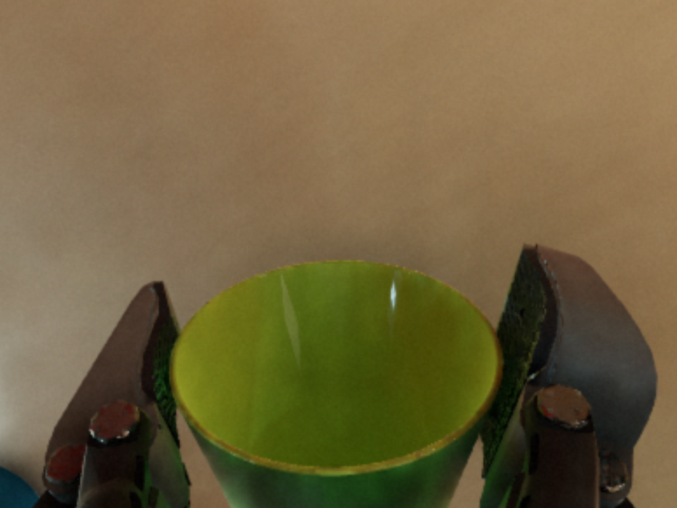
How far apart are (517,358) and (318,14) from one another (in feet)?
0.408

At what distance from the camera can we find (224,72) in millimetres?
175

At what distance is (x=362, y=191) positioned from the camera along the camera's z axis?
0.593ft

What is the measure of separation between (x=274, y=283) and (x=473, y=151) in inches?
3.22

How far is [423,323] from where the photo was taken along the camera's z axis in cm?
14.1

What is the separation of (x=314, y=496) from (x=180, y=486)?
0.030 m

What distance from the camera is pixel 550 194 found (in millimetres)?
172

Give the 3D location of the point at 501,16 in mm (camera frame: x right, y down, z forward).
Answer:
(50, -71, 159)

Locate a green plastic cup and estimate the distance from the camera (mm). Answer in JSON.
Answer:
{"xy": [330, 419], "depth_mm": 166}

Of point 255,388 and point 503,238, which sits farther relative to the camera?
point 503,238

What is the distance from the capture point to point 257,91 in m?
0.176

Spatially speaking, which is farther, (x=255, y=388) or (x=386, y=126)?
(x=386, y=126)

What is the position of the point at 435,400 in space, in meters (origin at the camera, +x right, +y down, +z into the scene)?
(0.028, 0.043, 0.142)

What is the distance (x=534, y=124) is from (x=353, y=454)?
0.417 feet

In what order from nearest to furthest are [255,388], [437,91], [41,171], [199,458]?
1. [255,388]
2. [437,91]
3. [41,171]
4. [199,458]

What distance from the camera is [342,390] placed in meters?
0.162

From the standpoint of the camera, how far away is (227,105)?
0.586 feet

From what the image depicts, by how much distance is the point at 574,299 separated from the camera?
86mm
